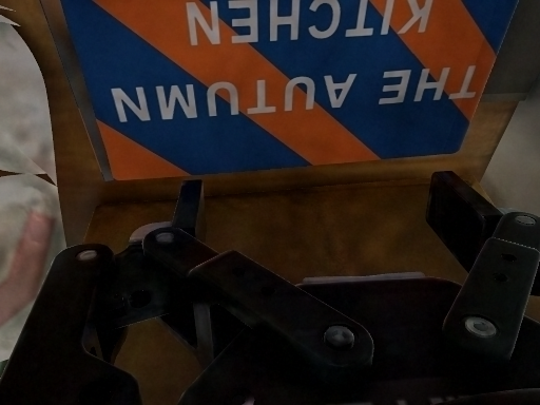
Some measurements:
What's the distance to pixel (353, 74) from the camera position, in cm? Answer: 15.7 centimetres
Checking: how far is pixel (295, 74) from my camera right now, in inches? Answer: 6.1 inches
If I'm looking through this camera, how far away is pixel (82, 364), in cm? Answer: 7.6 centimetres
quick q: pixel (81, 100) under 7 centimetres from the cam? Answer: no
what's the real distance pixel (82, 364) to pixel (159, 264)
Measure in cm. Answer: 3.4 centimetres
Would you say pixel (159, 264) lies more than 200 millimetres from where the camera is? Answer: no
